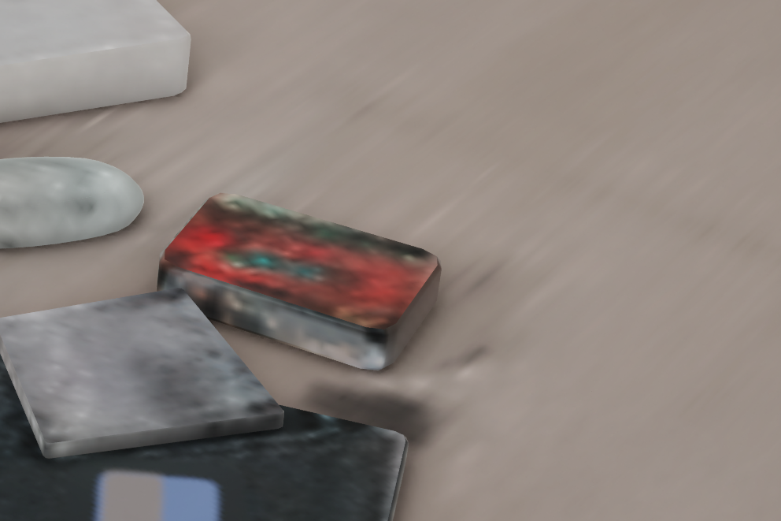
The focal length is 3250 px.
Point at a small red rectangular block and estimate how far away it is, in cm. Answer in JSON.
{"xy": [319, 278], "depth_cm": 133.9}
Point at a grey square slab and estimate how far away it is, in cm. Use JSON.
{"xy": [55, 363], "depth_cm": 126.3}
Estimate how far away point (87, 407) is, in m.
1.239
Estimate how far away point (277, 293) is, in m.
1.325
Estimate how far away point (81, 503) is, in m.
1.197
